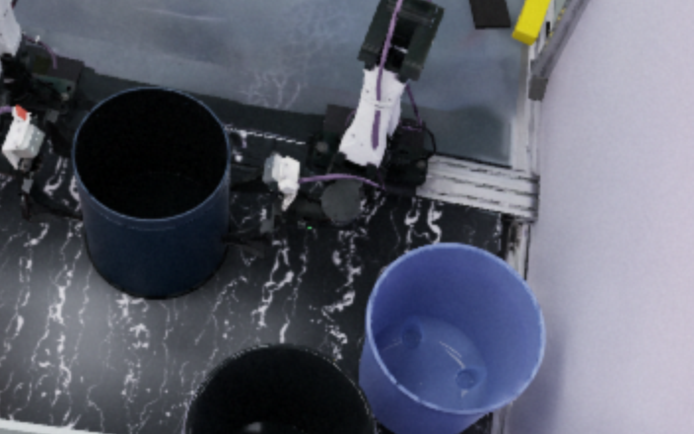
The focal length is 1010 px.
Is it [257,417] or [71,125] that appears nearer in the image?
[257,417]

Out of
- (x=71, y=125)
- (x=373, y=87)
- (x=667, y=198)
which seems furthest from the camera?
(x=71, y=125)

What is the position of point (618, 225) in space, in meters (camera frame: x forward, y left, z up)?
(1.335, -0.357, -0.012)

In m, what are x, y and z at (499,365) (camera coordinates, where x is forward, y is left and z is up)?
(1.529, -0.232, -0.227)

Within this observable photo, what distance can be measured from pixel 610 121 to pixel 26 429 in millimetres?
1073

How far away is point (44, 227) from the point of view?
1646 mm

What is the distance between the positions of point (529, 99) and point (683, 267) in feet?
2.745

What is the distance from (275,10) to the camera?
1909 mm

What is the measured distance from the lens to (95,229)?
147.7cm

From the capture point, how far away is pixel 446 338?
1.630m

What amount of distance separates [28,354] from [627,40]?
3.297ft

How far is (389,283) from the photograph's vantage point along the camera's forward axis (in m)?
1.435

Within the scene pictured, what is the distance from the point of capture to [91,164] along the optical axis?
1.558 m

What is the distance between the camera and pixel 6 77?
1.622 m

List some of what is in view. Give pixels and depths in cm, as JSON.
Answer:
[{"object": "dark blue bucket", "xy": [174, 231], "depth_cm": 142.5}, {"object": "black block", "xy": [485, 18], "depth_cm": 195.3}, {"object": "yellow block", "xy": [533, 2], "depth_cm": 196.3}]

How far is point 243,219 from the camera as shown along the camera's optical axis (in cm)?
170.0

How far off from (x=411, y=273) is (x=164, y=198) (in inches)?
18.27
